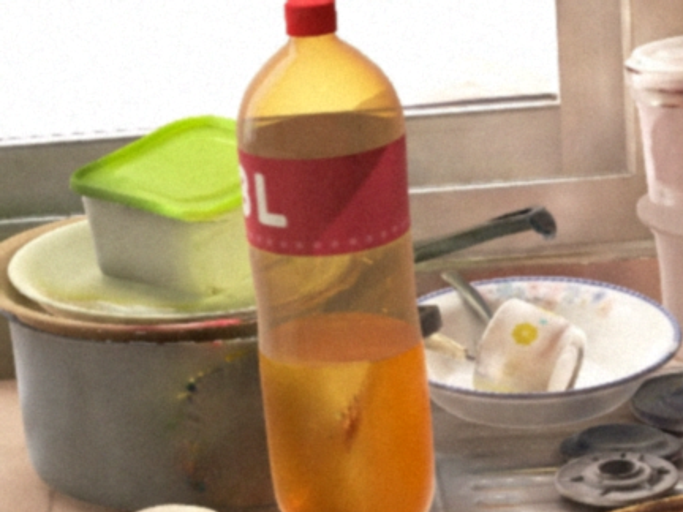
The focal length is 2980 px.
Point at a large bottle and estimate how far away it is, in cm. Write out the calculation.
Pixel: (334, 199)
Opposite edges: (256, 304), (415, 288)
Span in pixels = √((415 - 256)² + (304 - 288)²) = 160 px
Real span ≈ 10.0 cm
Depth = focal length × real span / span in pixels = 2980 × 10.0 / 160 = 186.2 cm
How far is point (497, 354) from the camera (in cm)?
211.6
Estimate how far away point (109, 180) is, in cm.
208.1
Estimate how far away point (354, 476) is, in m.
1.87
